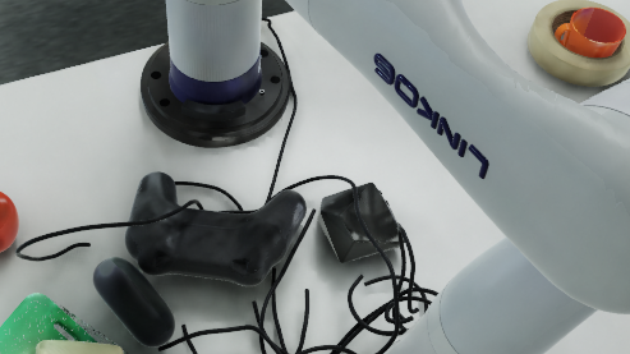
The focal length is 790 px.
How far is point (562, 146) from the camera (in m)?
0.33
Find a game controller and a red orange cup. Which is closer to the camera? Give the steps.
Game controller: at (249, 251), depth ≈ 67.1 cm
Red orange cup: at (602, 28), depth ≈ 89.0 cm
Compare the depths: 67.1 < 89.0
Closer to the camera: game controller
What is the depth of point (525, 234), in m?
0.36
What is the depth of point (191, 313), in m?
0.69
